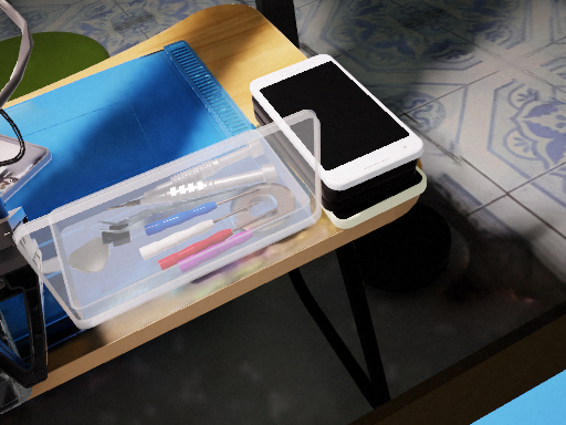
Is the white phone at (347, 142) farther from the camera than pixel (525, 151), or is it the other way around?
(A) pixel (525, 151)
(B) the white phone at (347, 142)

A

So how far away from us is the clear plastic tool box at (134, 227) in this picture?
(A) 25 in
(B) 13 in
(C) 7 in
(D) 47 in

B

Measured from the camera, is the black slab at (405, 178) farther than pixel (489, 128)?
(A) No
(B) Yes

A

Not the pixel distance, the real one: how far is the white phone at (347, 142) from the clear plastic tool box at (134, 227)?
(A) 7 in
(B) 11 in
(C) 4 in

A

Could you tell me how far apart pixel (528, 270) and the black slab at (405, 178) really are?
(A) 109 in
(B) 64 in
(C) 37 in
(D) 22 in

D

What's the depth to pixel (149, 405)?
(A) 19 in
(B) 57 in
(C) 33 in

C

